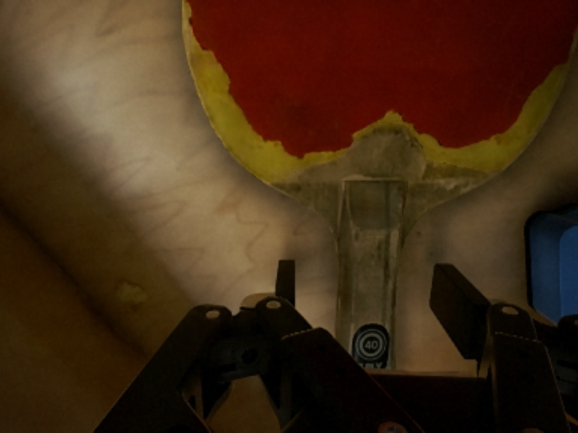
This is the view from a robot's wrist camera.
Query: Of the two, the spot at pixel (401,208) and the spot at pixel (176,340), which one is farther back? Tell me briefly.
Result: My answer is the spot at pixel (401,208).
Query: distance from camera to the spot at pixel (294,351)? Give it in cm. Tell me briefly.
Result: Roughly 9.1 cm.
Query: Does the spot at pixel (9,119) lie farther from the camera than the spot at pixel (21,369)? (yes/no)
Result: yes
